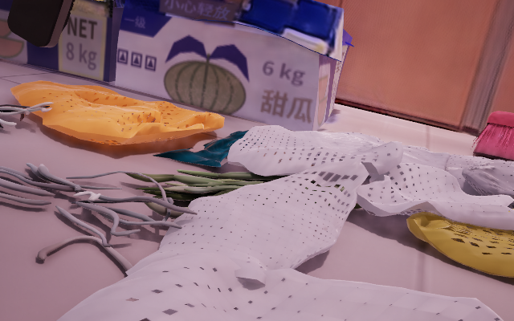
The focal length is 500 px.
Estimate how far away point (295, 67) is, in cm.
94.8
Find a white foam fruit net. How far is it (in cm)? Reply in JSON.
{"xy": [268, 238], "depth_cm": 42.8}
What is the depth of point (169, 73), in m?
1.019
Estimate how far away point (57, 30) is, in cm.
21.1
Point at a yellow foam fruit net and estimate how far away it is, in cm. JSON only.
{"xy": [462, 252], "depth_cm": 51.3}
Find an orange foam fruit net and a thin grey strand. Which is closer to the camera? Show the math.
Orange foam fruit net: pixel (187, 123), depth ≈ 76.8 cm
Thin grey strand: pixel (44, 250), depth ≈ 39.0 cm
Compare the depths: 39.0 < 76.8
Answer: thin grey strand
